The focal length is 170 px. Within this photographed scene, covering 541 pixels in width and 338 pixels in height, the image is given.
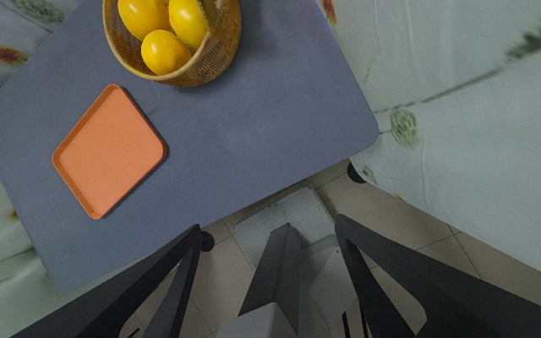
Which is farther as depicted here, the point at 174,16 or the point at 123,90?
the point at 123,90

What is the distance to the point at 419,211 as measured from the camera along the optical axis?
0.97m

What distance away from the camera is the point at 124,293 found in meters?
0.05

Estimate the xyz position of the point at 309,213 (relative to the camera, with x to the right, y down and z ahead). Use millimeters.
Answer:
(198, 224, 854)

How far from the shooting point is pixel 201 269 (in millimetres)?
1294

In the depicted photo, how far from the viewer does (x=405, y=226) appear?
997 millimetres

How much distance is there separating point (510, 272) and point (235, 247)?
5.207ft

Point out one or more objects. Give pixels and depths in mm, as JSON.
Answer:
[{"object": "orange tray", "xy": [123, 138], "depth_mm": 411}]

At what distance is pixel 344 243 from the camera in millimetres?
100

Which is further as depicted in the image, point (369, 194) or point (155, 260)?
point (369, 194)

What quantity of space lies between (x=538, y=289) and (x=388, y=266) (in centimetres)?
173.2

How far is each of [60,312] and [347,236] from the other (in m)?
0.11

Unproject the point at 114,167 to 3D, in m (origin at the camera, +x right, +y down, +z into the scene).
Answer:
(-0.392, -0.003, 0.425)

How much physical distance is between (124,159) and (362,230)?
52.7 cm

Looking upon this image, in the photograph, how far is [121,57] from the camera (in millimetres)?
305

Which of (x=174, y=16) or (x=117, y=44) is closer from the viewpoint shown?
(x=174, y=16)

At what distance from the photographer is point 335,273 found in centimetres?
70.2

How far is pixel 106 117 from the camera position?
414mm
